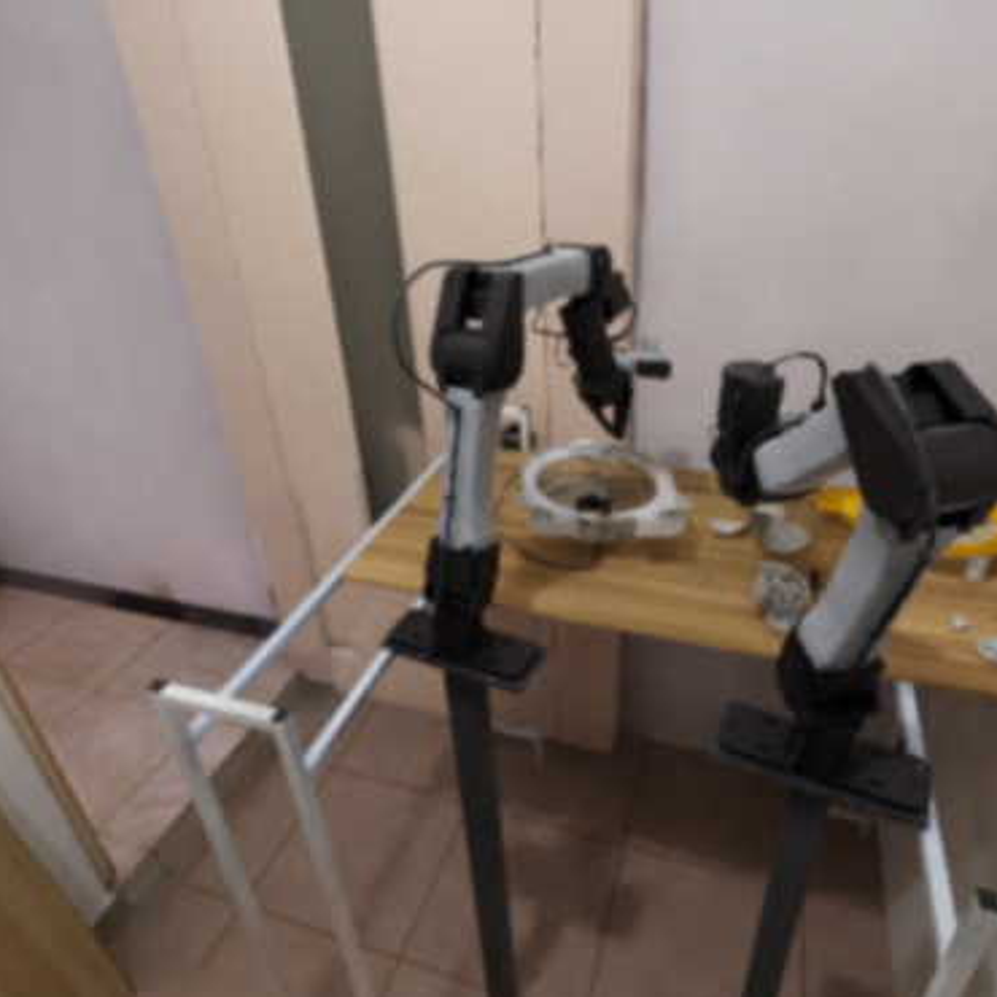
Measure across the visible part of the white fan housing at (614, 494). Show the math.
True size ≈ 26.7 cm
Opposite edges: (523, 480), (692, 506)
Size in the image = √((692 − 523)² + (506 − 480)²) = 171 px
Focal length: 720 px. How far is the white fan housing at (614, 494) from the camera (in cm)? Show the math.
Depth = focal length × true size / size in the image = 720 × 26.7 / 171 = 112.4 cm
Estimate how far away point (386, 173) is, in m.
1.355
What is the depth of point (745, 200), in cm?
124.6
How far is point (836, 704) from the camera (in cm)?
72.2
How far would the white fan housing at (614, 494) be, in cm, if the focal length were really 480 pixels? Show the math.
Depth = focal length × true size / size in the image = 480 × 26.7 / 171 = 74.9 cm
